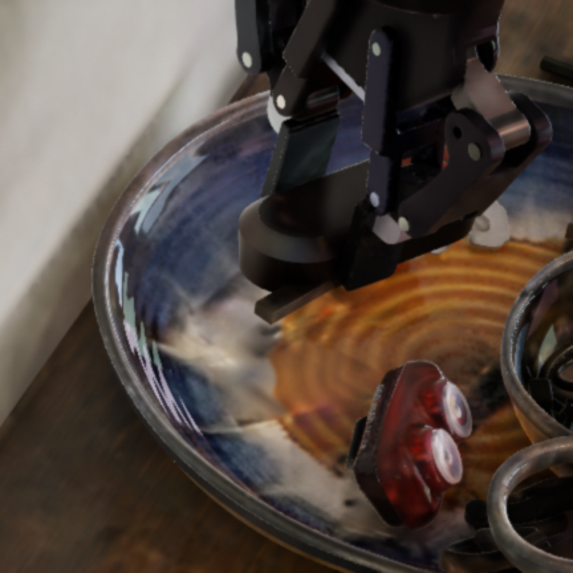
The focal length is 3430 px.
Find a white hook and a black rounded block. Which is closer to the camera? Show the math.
White hook: at (492, 214), depth ≈ 133.1 cm
Black rounded block: at (272, 244), depth ≈ 113.8 cm
Depths: 113.8 < 133.1
Closer to the camera: black rounded block
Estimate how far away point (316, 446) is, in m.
1.235
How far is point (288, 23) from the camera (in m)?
1.152
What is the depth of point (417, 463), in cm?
118.3
